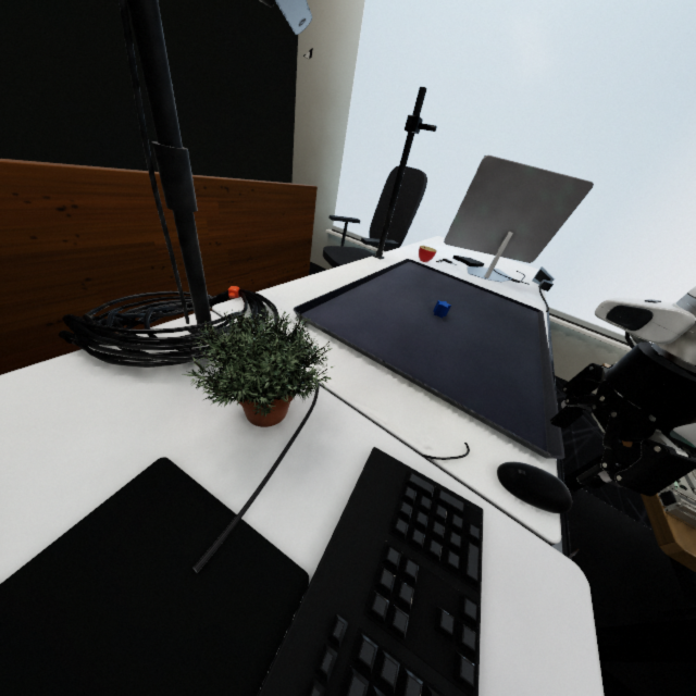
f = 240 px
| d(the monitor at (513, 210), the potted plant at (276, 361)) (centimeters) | 131 |
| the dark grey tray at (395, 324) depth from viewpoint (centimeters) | 67 |
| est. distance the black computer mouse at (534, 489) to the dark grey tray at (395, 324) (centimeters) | 44 |
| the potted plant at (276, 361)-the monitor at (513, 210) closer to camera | potted plant |
